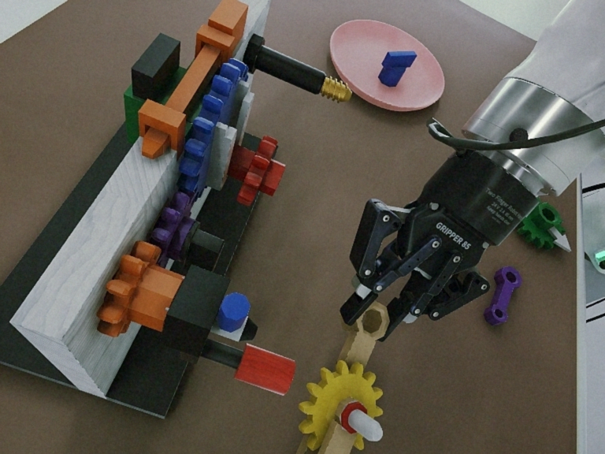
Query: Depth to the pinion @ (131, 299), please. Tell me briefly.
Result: Somewhere near 22.8cm.
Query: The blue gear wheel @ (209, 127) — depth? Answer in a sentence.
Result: The depth is 25.5cm.
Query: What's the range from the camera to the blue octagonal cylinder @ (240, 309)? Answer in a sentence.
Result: That's 22.4cm.
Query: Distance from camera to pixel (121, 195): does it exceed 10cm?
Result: yes
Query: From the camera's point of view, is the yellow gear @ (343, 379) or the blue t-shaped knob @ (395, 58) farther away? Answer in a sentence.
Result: The blue t-shaped knob sits farther back.
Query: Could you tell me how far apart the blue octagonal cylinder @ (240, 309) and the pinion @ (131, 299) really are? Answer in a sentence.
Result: It comes to 6.1cm.
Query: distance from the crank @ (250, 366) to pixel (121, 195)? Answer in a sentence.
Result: It's about 13.3cm.
